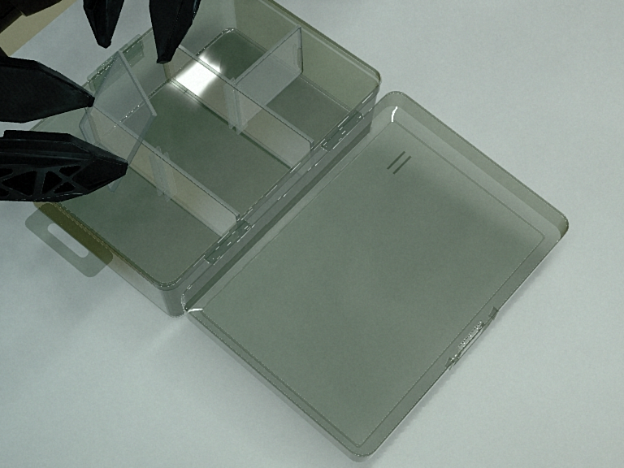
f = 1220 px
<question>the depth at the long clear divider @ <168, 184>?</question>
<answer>627 mm</answer>
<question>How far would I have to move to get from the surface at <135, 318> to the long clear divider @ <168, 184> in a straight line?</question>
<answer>71 mm</answer>
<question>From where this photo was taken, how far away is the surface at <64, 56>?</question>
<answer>691 mm</answer>
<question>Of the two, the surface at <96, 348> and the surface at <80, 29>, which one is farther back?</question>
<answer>The surface at <80, 29></answer>
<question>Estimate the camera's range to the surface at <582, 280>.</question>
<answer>612 mm</answer>
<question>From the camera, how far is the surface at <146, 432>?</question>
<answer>578 mm</answer>
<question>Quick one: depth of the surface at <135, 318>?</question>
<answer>608 mm</answer>
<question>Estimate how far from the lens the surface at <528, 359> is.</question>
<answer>591 mm</answer>
